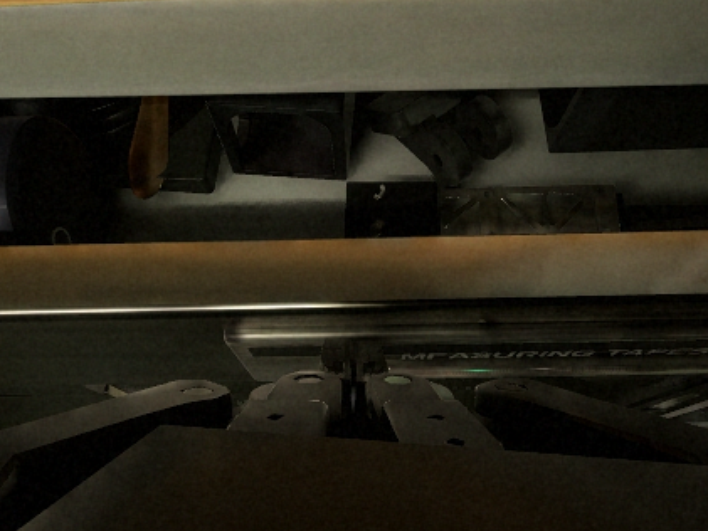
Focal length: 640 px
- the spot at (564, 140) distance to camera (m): 0.234
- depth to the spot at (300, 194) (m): 0.240
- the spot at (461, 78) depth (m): 0.156
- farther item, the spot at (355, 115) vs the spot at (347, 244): spot at (355, 115)
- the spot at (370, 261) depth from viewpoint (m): 0.150
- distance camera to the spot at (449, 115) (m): 0.241
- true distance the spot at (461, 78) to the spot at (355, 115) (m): 0.100
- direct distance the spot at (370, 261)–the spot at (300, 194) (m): 0.097
